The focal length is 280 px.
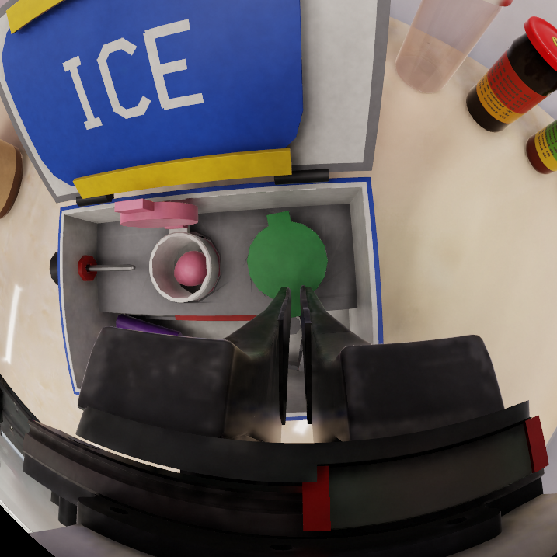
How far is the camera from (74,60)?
78 mm

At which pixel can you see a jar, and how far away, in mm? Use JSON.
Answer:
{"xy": [521, 60], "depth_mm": 115}

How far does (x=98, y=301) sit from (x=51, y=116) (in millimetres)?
153

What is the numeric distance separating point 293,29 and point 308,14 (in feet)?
0.038

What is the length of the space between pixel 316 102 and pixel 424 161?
172 millimetres

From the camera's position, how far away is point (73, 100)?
0.095m

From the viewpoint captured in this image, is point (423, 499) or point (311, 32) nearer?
point (423, 499)

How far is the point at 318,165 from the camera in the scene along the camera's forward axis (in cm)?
14.1

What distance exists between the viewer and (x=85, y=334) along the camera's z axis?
0.617 feet

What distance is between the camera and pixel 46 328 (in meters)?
0.268

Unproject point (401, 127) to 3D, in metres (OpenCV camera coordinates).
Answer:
(0.118, -0.145, 0.228)

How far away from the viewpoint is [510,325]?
0.738 feet

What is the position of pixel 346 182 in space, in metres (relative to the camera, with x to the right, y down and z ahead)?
(0.038, -0.053, 0.149)

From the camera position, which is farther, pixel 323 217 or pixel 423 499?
pixel 323 217

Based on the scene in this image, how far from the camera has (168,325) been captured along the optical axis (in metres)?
0.245

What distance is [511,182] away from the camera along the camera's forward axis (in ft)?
0.717

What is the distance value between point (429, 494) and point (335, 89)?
13.7 centimetres
